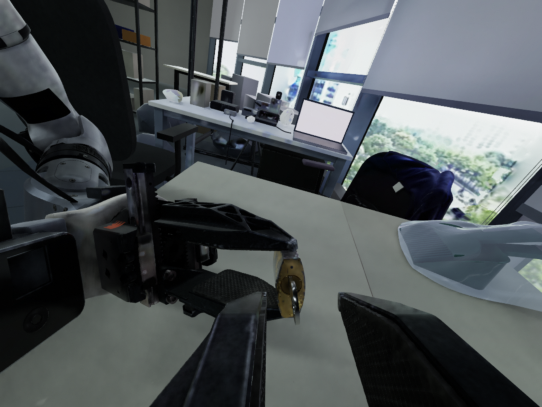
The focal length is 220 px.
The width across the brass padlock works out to 1.1 centimeters.
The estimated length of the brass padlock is 2.7 centimeters.
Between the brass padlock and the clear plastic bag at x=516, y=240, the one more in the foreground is the brass padlock.
